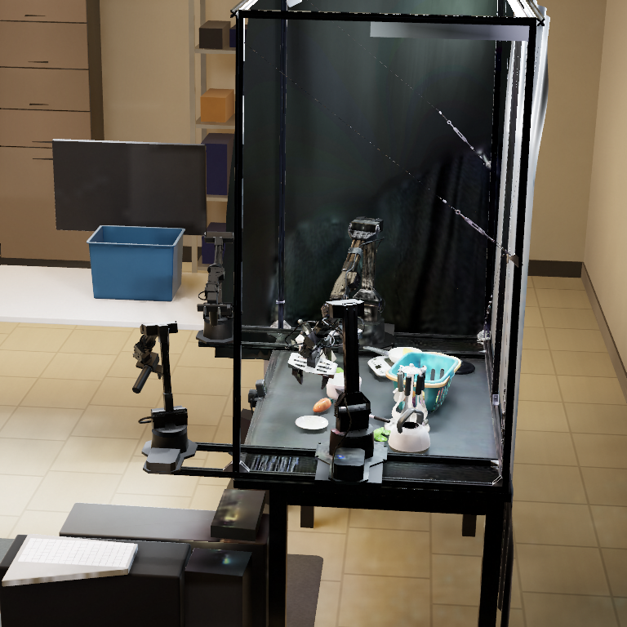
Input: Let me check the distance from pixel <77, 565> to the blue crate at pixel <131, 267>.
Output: 1.75 m
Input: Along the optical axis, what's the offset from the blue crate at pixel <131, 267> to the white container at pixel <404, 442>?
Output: -1.35 m
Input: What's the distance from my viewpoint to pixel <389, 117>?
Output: 4.61 m
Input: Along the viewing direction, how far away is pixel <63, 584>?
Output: 3.76 m
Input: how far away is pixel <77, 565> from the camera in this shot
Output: 3.74 m
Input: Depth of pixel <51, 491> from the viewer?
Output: 5.30 m
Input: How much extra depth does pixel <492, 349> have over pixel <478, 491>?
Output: 1.06 m
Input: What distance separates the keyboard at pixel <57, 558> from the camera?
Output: 3.77 m
